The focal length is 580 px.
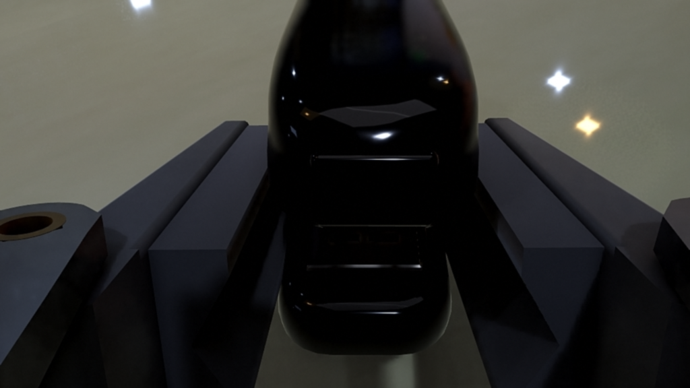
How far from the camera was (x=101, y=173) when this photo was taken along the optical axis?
0.182 metres

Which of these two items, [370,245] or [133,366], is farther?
[370,245]

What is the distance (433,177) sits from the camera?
58mm

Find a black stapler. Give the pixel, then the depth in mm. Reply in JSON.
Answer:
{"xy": [364, 103], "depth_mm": 58}

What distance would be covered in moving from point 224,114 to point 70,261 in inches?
6.51

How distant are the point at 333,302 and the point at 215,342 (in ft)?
0.092

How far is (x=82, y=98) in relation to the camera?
211mm

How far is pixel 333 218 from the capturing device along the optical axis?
60 mm

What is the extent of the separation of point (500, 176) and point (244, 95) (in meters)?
0.149

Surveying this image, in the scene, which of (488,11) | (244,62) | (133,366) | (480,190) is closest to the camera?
(133,366)

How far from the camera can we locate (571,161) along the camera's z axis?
0.077 meters

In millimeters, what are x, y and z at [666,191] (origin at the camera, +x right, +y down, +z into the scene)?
(94, -1, 167)

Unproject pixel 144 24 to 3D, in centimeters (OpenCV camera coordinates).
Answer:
(-8.6, -7.3, 24.8)

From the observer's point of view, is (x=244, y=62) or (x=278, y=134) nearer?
(x=278, y=134)

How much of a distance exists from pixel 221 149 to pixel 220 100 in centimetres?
12.6

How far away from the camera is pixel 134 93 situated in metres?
0.212

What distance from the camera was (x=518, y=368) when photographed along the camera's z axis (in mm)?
62

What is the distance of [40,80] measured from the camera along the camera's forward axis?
0.722 feet
